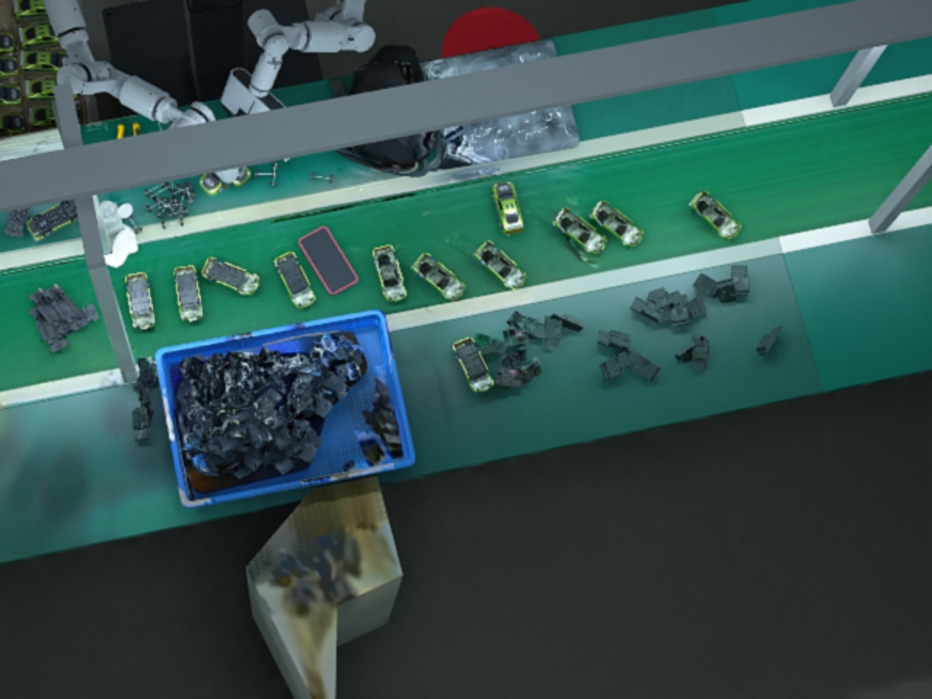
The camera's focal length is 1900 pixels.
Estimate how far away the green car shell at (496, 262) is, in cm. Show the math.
Real size ≈ 13.9 cm
Edges: (480, 247), (521, 285)
Size in pixels = √((521 - 480)² + (285 - 247)²) = 56 px
Depth = focal length · real size / size in pixels = 1900 · 13.9 / 56 = 471.6 cm
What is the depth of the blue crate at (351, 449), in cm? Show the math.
Real size ≈ 56.4 cm
Edges: (167, 429), (400, 387)
Size in pixels = √((400 - 167)² + (429 - 387)²) = 237 px
Depth = focal length · real size / size in pixels = 1900 · 56.4 / 237 = 452.2 cm
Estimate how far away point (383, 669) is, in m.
5.18
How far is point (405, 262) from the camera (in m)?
4.72
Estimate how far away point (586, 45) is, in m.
4.90
